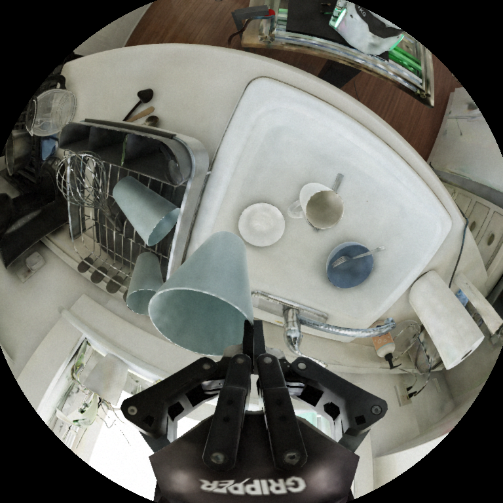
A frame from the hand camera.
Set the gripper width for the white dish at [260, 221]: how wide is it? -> 137 millimeters
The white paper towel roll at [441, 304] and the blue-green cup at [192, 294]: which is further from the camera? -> the white paper towel roll
